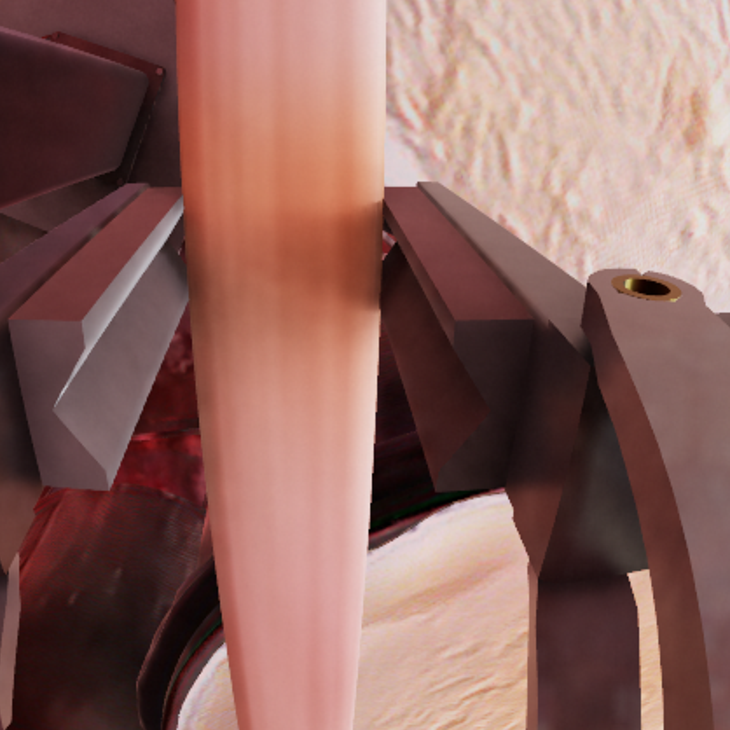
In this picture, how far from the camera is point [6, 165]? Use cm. 45.6 cm
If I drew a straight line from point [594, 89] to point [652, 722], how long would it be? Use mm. 341 mm
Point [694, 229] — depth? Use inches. 8.5 in
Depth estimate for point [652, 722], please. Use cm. 31.6 cm
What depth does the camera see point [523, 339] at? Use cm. 5.8 cm
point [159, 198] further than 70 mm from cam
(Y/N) Y
